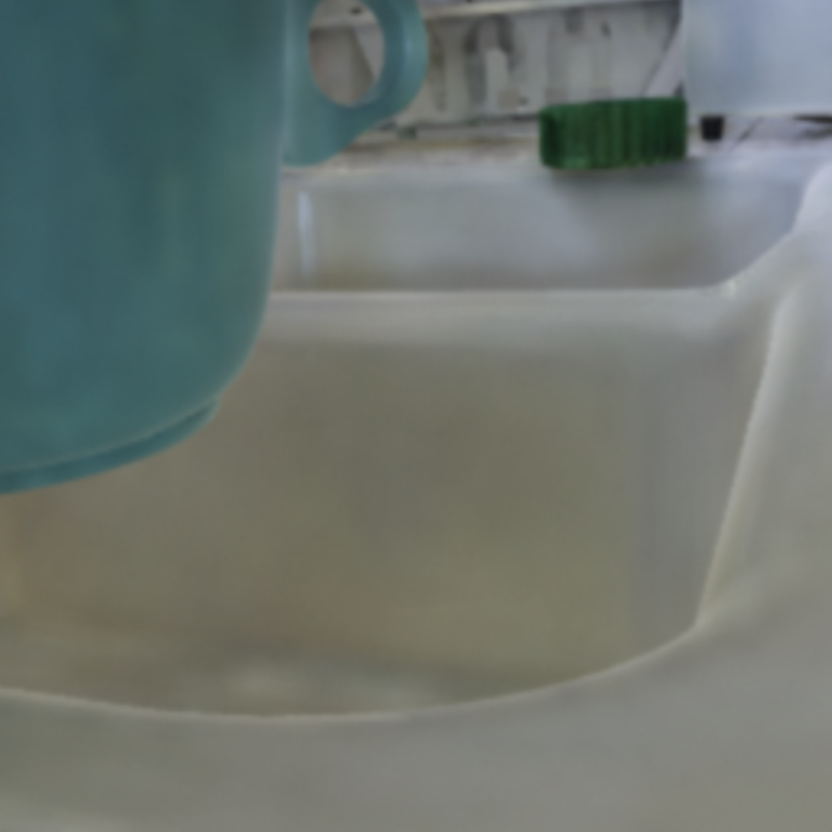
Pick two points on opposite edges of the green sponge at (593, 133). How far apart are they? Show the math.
Real size ≈ 9.9 cm
Opposite edges: (540, 133), (689, 133)
Size in pixels = 689 - 540 = 149 px
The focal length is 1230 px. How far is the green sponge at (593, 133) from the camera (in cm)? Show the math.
Depth = focal length × real size / size in pixels = 1230 × 9.9 / 149 = 81.7 cm
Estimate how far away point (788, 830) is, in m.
0.108
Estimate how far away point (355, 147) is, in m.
1.221
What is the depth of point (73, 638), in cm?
59.6
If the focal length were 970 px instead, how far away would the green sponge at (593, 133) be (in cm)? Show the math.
Depth = focal length × real size / size in pixels = 970 × 9.9 / 149 = 64.4 cm
